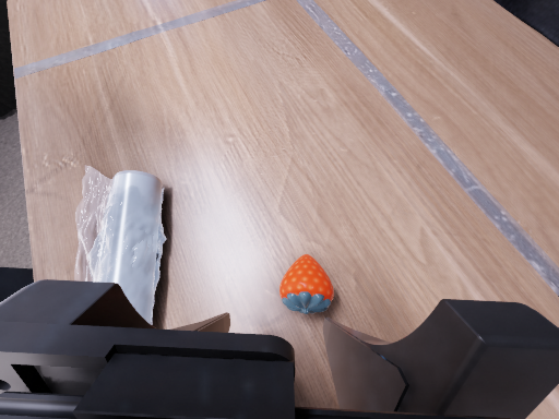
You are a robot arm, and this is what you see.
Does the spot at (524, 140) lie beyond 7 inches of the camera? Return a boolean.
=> true
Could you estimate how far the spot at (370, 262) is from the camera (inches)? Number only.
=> 8.6
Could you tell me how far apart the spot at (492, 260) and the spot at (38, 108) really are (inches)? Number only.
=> 22.7
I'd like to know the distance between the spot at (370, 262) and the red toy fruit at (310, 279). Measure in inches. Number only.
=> 3.2
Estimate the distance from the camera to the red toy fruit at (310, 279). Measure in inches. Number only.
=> 6.7
